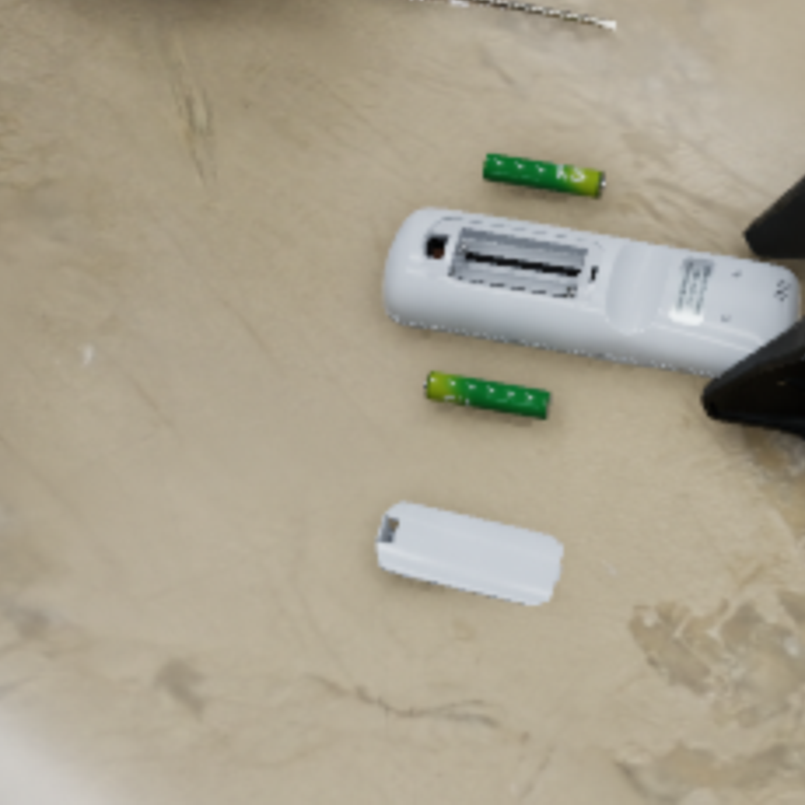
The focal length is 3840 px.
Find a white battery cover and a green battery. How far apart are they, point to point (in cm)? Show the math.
White battery cover: at (530, 579), depth ≈ 128.4 cm
Green battery: at (470, 390), depth ≈ 131.9 cm
Offset across the image ≈ 6.4 cm
Depth offset = 131.9 - 128.4 = 3.5 cm
Straight-line distance = √(offset across the image² + depth offset²) = √(6.4² + 3.5²) = 7.3 cm
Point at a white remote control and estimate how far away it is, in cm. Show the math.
Position in the image: (519, 278)
Opposite edges: (581, 356), (602, 235)
Size in the image = √((602 - 581)² + (356 - 235)²) = 123 px
Physical size ≈ 4.4 cm
Depth = focal length × physical size / size in the image = 3840 × 4.4 / 123 = 137.4 cm
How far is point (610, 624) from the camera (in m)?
1.275
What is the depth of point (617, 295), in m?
1.330
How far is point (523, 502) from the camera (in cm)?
130.4
